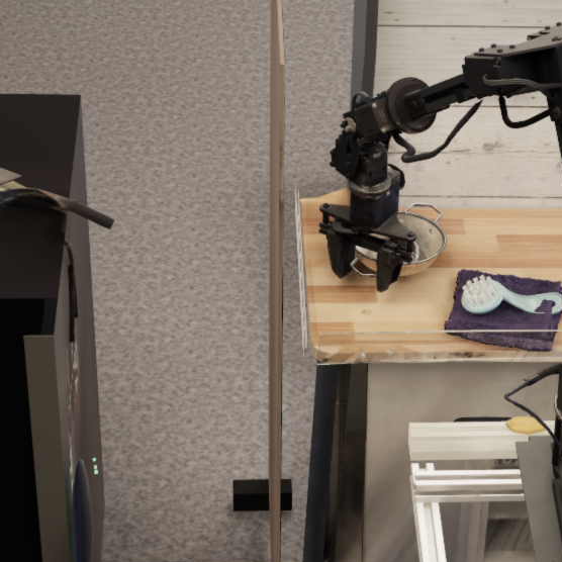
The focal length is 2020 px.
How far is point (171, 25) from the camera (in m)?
3.641
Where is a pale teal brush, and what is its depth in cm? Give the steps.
Location: (487, 299)
Endpoints: (463, 293), (561, 295)
Size in pixels = √((561 − 463)² + (295 − 293)²) = 98 px
Actual size ≈ 9.8 cm
Depth = focal length × actual size / size in pixels = 2020 × 9.8 / 98 = 202.0 cm
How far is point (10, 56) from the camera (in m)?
3.505
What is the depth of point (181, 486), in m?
2.621
